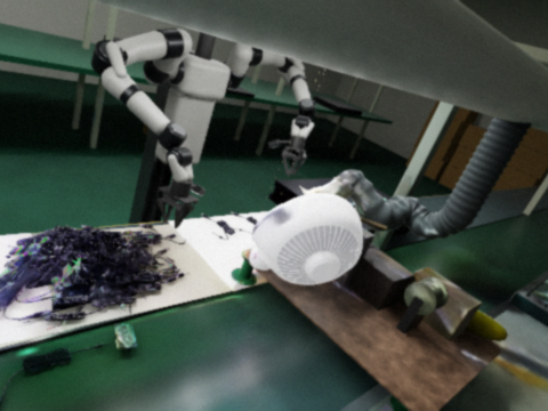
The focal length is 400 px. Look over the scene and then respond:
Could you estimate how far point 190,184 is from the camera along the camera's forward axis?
1118mm

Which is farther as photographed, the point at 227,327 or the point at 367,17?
the point at 227,327

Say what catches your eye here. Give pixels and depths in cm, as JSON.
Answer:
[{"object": "white desk fan", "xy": [333, 240], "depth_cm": 94.1}, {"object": "brown slab", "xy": [403, 322], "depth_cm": 103.2}]

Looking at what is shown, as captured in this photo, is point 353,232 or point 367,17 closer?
point 367,17

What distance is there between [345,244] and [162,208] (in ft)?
1.72

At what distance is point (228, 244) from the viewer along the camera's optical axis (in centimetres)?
129.8

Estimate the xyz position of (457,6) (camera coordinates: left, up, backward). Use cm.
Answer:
(-26.0, 28.3, -58.8)

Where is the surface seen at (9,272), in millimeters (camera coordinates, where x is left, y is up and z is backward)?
(571, -144, -848)

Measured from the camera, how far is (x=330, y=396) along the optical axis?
35.11 inches

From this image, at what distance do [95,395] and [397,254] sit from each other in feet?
4.33

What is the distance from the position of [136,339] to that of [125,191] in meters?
2.31

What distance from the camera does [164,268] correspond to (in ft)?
3.53

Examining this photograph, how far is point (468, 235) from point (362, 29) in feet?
6.86

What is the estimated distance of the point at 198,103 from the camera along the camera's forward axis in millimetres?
1493

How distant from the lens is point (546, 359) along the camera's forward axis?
1.33 metres

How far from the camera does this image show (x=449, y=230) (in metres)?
1.26

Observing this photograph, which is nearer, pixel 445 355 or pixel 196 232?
pixel 445 355

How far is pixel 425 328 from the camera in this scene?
109.1cm
